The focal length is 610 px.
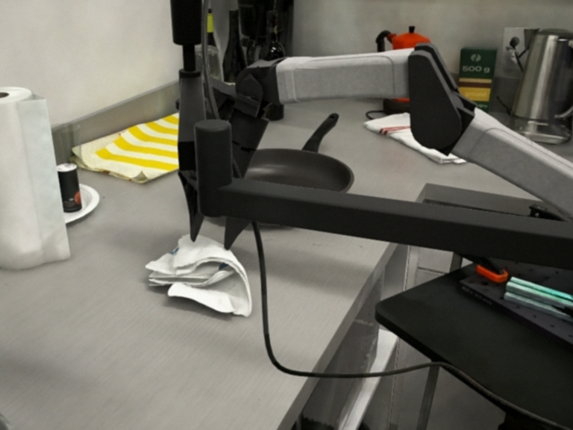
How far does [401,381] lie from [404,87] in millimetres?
1059

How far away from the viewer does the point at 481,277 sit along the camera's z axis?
0.910 meters

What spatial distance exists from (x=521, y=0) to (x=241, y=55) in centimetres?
79.9

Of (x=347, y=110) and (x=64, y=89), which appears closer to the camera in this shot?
(x=64, y=89)

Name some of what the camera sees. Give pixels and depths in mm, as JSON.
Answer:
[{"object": "dark bottle", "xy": [269, 49], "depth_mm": 1681}, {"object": "steel electric kettle", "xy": [544, 105], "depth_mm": 1568}, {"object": "white cloth", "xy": [200, 278], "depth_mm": 918}, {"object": "paper towel roll", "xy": [11, 157], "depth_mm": 922}]

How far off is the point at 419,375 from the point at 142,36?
1.158 meters

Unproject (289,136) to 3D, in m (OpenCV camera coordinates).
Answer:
(0.009, -0.209, 1.642)

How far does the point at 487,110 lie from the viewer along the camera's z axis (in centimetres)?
182.8

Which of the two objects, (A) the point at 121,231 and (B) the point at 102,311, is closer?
(B) the point at 102,311

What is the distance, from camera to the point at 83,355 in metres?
0.804

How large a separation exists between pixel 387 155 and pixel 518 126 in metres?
0.378

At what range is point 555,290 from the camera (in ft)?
2.735

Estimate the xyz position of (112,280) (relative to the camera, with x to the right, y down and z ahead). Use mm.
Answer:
(-282, 106, 976)

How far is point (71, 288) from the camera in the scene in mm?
952

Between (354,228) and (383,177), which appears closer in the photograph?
(354,228)

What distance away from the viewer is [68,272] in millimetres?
994

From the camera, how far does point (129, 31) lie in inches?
61.80

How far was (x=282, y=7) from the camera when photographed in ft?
6.313
